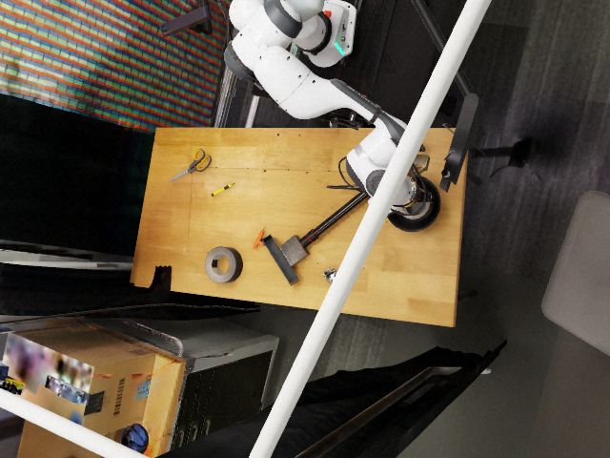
<question>From where this photo was taken, how far away is the dark grey tape roll near (232,258)? Answer in centimetres. No need to be exact. Write numbers in words.</question>
<answer>two hundred seventeen centimetres</answer>
<question>Would you say the point at (447,230) is behind the point at (198,122), depth-wise, from the camera's view? True or false?</question>
<answer>false</answer>
<question>I'd like to know the distance between the dark grey tape roll near (232,258) and the point at (447,230). Answer in centimetres. No need to be exact. Write numbers in words.</question>
<answer>seventy-three centimetres</answer>
<question>how far away is the scissors near (190,169) from the camera in this shot
Answer in centimetres. No need to be exact. Write numbers in words.</question>
<answer>two hundred thirty-one centimetres</answer>
